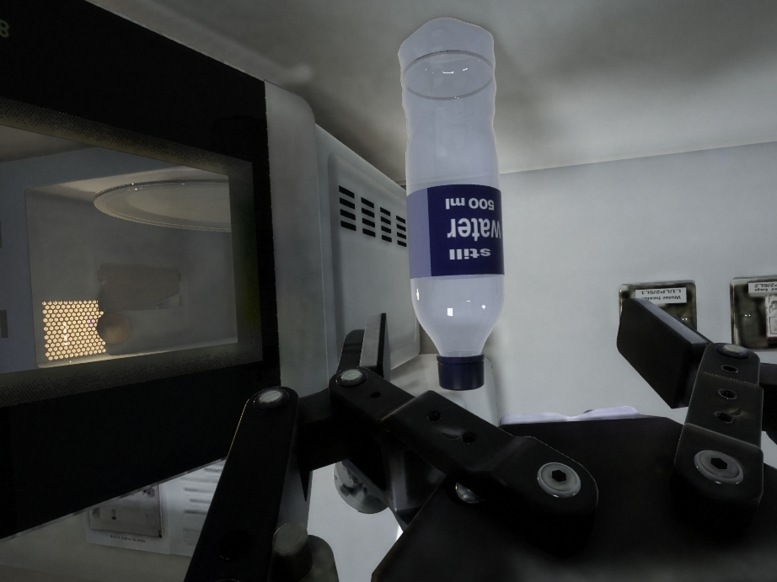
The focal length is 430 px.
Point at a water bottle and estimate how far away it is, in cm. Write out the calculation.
Position in the image: (442, 164)
Edges: (444, 17), (462, 356)
Size in pixels = √((462 − 444)² + (356 − 17)²) = 339 px
True size ≈ 19.8 cm
Distance = focal length × true size / size in pixels = 430 × 19.8 / 339 = 25.1 cm
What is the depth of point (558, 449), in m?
0.083
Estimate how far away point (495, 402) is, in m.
0.575
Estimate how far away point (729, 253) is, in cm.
50.2
